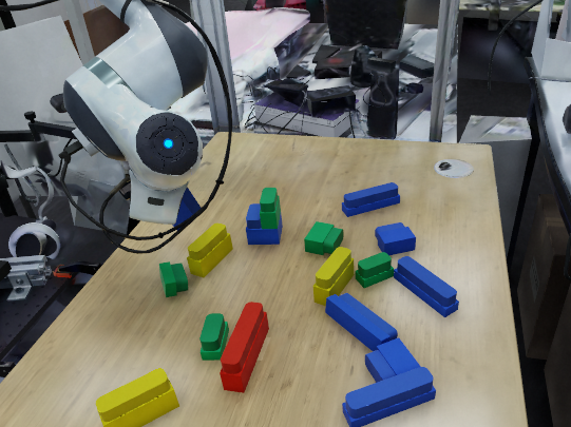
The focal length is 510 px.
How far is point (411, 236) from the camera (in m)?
0.969
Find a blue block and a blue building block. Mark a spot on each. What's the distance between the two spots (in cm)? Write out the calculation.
Blue block: at (252, 234), depth ≈ 100.6 cm
Blue building block: at (408, 393), depth ≈ 68.3 cm
Difference across the image ≈ 33.1 cm
Depth difference = 100.6 - 68.3 = 32.3 cm
Distance = √(difference across the image² + depth difference²) = √(33.1² + 32.3²) = 46.2 cm
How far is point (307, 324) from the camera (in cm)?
83.8
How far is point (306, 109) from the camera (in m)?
1.514
